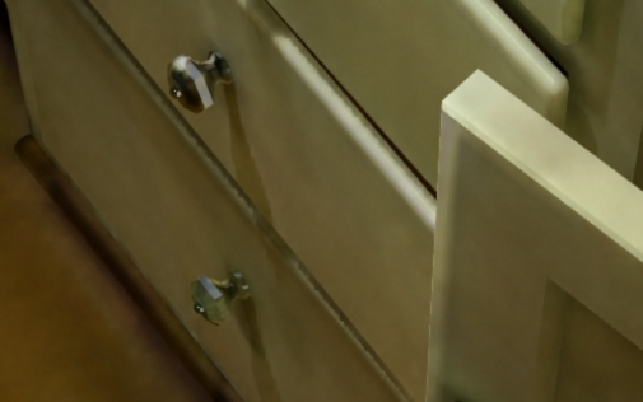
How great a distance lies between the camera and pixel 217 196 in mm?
1363

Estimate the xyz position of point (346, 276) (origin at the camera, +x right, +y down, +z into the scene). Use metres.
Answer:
(0.012, 0.036, 1.235)

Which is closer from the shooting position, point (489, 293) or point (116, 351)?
point (489, 293)

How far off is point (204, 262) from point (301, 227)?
204mm

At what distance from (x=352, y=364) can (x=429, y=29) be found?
1.171 feet

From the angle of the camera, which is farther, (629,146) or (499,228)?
(629,146)

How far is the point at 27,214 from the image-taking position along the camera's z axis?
166.2cm

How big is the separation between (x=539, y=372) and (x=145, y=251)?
0.727 metres

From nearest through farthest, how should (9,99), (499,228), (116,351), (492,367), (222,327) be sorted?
(499,228)
(492,367)
(222,327)
(116,351)
(9,99)

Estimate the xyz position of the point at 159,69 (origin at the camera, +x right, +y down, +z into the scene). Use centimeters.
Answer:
(-8.3, -6.8, 132.6)

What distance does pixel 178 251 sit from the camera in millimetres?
1485

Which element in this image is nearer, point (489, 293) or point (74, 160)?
point (489, 293)

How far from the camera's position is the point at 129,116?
142.7cm

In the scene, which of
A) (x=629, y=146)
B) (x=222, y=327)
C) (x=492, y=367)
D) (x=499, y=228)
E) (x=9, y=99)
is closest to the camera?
(x=499, y=228)

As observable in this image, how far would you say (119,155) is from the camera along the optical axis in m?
1.488

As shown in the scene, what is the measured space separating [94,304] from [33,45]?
0.625ft

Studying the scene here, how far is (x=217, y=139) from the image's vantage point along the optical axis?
1.303 m

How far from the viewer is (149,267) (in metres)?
1.563

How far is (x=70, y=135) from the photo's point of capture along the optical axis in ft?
5.114

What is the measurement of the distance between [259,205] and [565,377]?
0.471 m

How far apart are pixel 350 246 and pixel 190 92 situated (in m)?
0.106

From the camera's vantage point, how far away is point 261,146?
124.6 cm

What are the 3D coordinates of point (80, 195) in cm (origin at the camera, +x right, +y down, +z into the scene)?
(-15.5, -0.4, 165.5)
